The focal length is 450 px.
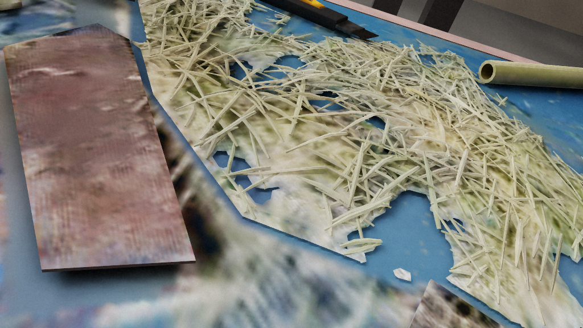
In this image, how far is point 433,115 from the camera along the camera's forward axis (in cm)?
35.4

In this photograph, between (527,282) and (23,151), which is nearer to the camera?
(23,151)

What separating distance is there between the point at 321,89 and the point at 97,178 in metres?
0.180

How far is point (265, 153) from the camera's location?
26.5 cm

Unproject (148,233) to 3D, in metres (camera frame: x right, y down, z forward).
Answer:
(-0.064, 0.031, 0.200)

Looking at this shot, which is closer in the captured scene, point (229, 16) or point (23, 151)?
point (23, 151)

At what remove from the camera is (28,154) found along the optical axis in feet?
0.711

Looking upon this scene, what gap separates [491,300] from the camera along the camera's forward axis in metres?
0.228

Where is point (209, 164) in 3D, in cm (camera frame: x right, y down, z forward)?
(-4.6, 0.0, 25.2)

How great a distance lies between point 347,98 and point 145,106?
140 mm

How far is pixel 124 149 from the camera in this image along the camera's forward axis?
0.769 ft

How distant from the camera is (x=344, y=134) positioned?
11.57 inches

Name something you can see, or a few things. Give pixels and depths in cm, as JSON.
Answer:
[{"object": "pale green bamboo stalk", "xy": [565, 75], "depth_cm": 44.5}]

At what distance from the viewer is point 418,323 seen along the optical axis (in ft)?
0.677

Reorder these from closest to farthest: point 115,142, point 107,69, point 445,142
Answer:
1. point 115,142
2. point 107,69
3. point 445,142

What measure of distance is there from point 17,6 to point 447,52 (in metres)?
0.378

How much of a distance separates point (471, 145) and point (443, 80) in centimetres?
9.6

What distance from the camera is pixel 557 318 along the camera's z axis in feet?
0.757
